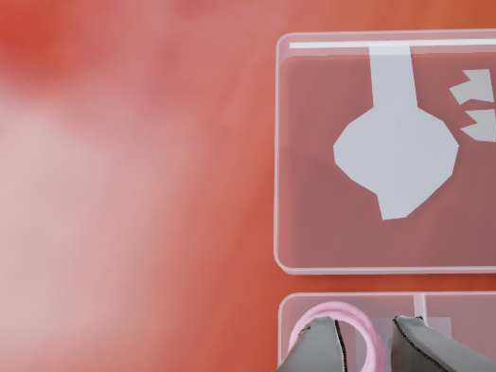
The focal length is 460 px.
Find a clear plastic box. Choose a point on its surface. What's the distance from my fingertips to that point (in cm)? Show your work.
Where the fingertips would meet: at (362, 350), depth ≈ 8.1 cm
Clear plastic box: at (463, 191), depth ≈ 12.2 cm
Ahead = object depth − fingertip depth = 12.2 − 8.1 = 4.1 cm
Right of the fingertips ≈ 3.2 cm
Down from the fingertips ≈ -2.8 cm
Total distance = √(ahead² + right² + down²) = √(4.1² + 3.2² + (-2.8)²) = 5.9 cm
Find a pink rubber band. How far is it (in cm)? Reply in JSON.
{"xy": [376, 339], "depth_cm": 10.7}
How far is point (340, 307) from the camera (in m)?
0.109
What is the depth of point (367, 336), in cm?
10.6
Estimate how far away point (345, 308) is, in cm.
10.9
